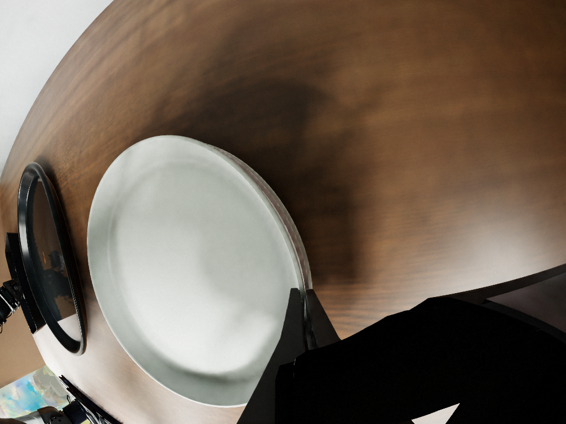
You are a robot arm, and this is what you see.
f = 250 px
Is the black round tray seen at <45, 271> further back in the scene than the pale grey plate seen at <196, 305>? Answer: Yes.
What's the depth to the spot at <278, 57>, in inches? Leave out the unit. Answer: 5.6
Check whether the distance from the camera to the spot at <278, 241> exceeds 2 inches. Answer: Yes.
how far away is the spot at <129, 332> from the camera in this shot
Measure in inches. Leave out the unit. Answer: 6.7
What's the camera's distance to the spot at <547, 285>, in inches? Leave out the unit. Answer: 0.4
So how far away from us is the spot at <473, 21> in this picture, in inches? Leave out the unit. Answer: 3.7
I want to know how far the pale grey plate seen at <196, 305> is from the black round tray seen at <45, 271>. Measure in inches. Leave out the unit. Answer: 17.8
